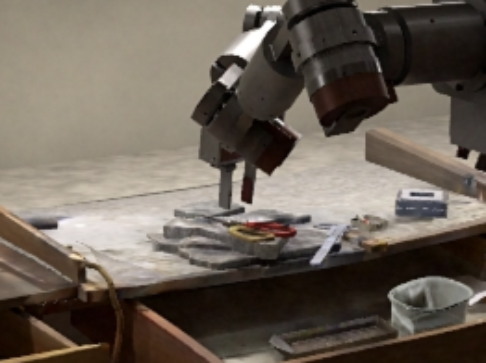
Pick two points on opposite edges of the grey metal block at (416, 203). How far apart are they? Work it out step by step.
Actual span ≈ 9.5 cm
Opposite edges: (395, 203), (448, 203)
Span in pixels = 448 - 395 = 53 px
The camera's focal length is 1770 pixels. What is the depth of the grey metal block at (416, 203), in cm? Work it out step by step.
Distance from the camera = focal length × actual span / span in pixels = 1770 × 9.5 / 53 = 317.3 cm
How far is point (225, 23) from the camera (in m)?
3.66
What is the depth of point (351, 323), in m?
2.96
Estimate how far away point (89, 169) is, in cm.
346.4
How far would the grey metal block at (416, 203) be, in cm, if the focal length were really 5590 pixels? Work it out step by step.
Distance from the camera = focal length × actual span / span in pixels = 5590 × 9.5 / 53 = 1002.0 cm
